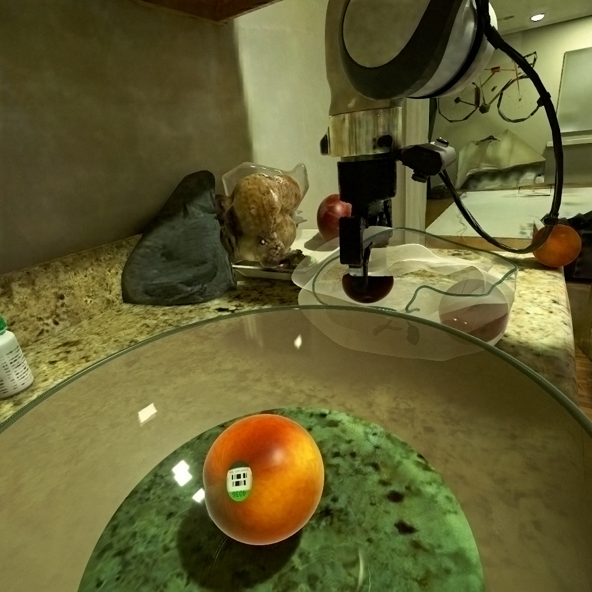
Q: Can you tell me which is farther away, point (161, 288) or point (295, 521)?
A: point (161, 288)
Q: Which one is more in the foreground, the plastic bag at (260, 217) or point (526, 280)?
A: point (526, 280)
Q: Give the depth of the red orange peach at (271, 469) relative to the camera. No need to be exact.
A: 8 inches
